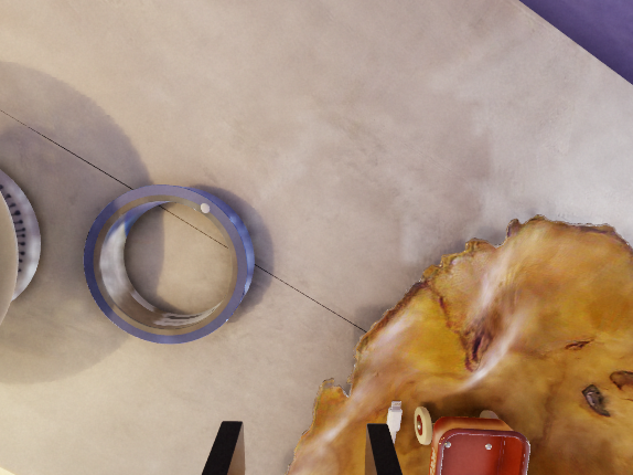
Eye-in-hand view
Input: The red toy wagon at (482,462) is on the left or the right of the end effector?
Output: right
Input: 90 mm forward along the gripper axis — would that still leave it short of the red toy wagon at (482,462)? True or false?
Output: false
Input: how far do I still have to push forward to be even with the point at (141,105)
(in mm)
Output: Approximately 108 mm.
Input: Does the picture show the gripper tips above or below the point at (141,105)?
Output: Below.
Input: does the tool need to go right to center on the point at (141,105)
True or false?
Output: false
